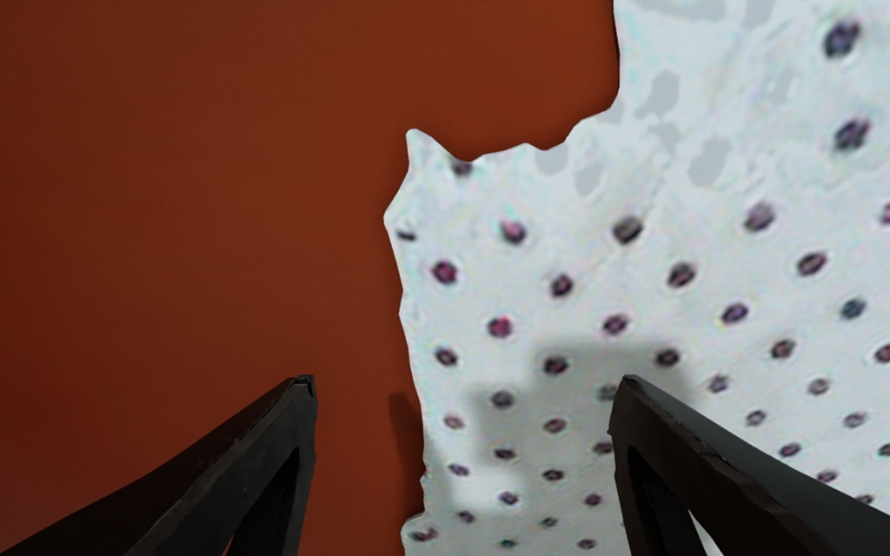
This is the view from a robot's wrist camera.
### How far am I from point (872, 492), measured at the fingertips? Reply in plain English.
Around 16.6 cm, I'd say.

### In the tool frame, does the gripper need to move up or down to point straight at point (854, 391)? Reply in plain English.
You'd move down.

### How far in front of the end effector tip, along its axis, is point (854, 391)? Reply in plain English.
Roughly 3.3 cm ahead of the tips.

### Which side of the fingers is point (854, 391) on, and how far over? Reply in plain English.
Something like 11.8 cm right.

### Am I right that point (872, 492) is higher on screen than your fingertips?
No.

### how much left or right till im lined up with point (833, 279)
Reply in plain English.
9.6 cm right, approximately.

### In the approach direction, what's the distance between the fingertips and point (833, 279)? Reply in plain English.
Something like 3.4 cm.

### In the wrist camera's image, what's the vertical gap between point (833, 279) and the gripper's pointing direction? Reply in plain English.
Around 1.0 cm up, I think.

